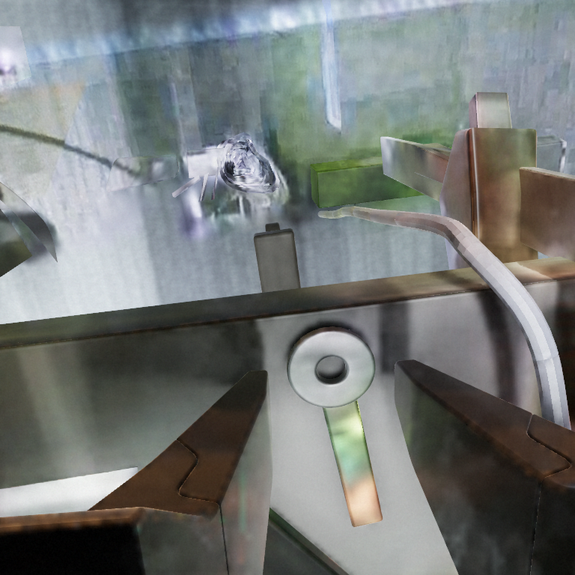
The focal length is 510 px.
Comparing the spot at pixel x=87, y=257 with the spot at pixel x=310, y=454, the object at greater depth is the spot at pixel x=87, y=257.
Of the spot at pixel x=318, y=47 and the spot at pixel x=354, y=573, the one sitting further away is the spot at pixel x=318, y=47.
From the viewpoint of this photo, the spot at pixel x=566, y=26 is 876 millimetres away.
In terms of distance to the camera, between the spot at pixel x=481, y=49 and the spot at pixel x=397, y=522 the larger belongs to the spot at pixel x=481, y=49.
